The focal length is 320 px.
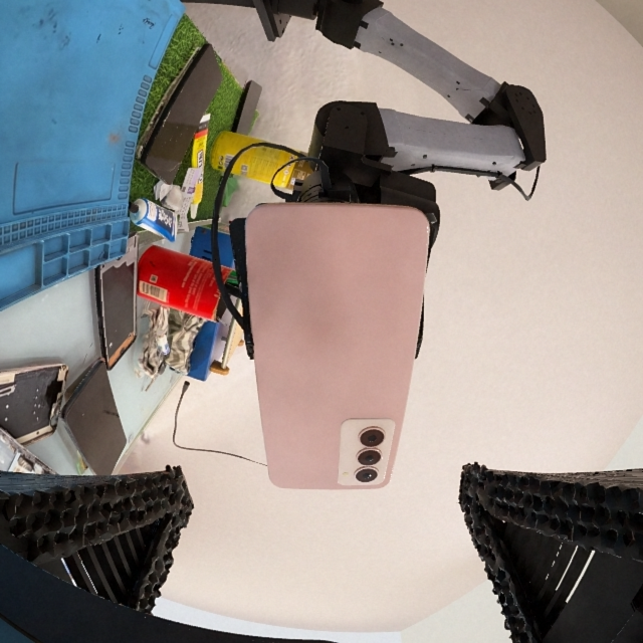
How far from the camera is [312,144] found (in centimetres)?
27.9

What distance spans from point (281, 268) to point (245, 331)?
0.035 metres

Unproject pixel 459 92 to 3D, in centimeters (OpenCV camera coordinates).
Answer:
(17.5, -29.0, 31.2)

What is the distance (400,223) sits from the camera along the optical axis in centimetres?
11.9

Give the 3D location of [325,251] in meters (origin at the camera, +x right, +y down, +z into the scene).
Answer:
(0.001, -0.027, 0.124)

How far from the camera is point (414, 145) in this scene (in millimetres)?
268

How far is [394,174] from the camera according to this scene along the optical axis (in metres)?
0.274

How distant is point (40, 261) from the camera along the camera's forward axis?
0.161m

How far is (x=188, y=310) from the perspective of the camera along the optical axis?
1.156ft

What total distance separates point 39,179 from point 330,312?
0.208 metres

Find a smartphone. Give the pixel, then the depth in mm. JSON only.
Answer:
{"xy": [319, 310], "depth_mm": 134}

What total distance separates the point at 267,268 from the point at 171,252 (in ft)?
0.906

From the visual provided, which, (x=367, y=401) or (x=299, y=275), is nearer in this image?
(x=299, y=275)

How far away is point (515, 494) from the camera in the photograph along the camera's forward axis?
6.2cm

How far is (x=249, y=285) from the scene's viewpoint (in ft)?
0.427

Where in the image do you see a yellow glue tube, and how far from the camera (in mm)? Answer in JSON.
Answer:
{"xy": [200, 150], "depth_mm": 360}

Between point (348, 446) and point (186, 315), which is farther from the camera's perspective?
point (186, 315)

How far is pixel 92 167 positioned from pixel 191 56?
170mm

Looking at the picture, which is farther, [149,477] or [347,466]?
[347,466]
